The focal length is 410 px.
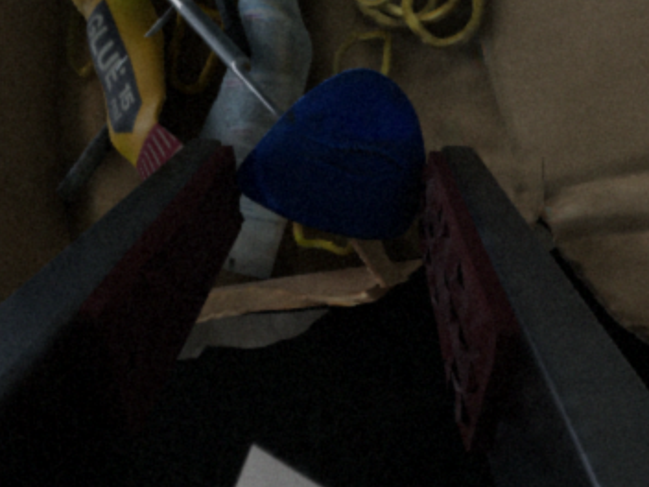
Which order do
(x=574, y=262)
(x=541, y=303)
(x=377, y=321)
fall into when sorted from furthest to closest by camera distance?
1. (x=377, y=321)
2. (x=574, y=262)
3. (x=541, y=303)

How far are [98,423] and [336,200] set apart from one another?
4.4 centimetres

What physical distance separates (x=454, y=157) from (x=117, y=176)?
12.4 centimetres

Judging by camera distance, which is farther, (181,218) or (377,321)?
(377,321)

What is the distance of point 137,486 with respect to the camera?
149 millimetres

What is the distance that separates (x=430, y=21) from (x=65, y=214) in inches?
5.53

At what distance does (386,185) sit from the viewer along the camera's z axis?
2.70 inches

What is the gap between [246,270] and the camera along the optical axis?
12.5cm

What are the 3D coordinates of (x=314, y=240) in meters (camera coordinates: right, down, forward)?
(-0.002, -0.003, 0.120)

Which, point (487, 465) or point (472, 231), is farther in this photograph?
point (487, 465)

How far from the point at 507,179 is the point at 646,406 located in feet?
0.285

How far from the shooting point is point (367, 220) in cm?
7.3

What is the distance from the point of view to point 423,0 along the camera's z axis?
0.370ft

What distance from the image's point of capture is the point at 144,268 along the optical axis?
0.144ft

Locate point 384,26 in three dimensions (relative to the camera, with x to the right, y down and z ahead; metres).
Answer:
(0.019, -0.067, 0.116)

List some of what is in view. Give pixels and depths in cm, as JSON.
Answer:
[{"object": "yellow glue tube", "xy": [133, 102], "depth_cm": 11.8}, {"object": "blue triangular pick", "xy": [325, 148], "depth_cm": 6.5}]

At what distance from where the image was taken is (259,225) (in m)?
0.121

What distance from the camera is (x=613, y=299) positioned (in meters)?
0.095
